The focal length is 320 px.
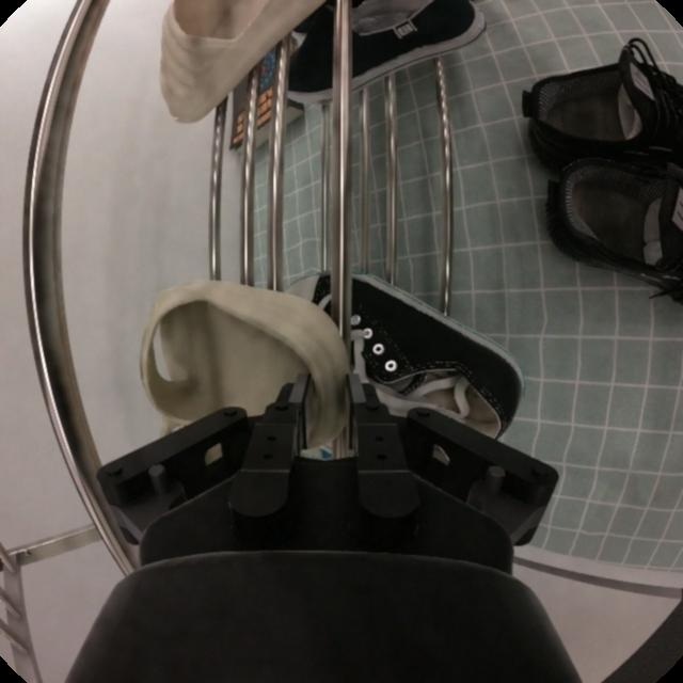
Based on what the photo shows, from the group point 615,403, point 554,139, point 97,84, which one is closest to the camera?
point 554,139

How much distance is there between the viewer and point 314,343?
0.15m

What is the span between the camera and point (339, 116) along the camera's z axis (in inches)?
5.77

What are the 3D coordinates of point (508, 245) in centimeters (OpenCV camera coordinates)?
(17.2, -9.9, 29.0)

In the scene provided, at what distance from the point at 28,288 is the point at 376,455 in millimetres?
116

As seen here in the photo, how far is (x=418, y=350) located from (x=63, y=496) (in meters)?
0.58

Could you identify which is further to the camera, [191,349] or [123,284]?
[123,284]

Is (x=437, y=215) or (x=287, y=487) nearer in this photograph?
(x=287, y=487)

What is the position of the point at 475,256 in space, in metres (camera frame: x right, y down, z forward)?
(0.145, -0.092, 0.318)

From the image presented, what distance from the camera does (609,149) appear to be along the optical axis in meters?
0.15

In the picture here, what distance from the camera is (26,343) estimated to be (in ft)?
1.02

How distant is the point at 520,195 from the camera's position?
0.882ft

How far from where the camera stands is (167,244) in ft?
1.58

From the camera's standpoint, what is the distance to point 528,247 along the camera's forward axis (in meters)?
0.28

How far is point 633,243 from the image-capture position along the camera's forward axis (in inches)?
7.25

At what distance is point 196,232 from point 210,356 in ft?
1.25

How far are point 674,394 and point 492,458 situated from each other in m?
0.30
